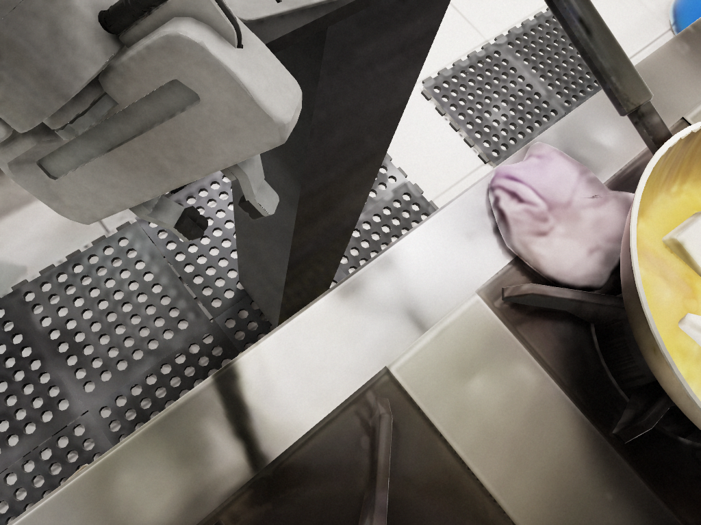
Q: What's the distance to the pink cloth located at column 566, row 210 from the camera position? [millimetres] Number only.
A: 424
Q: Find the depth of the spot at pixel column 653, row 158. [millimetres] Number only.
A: 375
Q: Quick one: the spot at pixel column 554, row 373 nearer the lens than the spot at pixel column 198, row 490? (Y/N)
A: N
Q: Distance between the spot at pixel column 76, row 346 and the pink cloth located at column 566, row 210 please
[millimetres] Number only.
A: 1008
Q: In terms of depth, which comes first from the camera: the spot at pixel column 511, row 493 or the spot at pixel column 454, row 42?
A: spot at pixel column 511, row 493
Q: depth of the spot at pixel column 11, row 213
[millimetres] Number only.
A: 1174
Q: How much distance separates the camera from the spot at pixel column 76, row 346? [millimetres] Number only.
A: 1086
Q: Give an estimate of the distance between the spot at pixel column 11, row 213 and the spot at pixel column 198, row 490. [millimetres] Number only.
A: 1091
